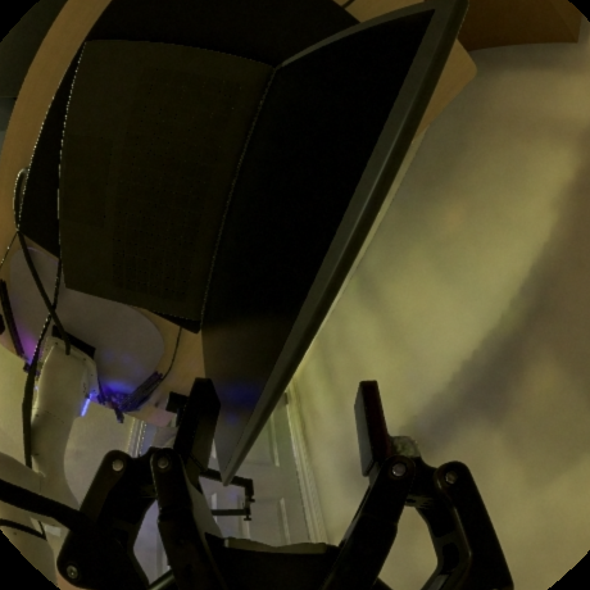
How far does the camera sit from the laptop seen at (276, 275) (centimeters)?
12.2
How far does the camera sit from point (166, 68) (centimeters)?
18.0
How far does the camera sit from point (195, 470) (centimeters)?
8.4
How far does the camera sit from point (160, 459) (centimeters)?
7.3
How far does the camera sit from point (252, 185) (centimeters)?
18.6
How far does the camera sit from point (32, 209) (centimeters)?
23.7
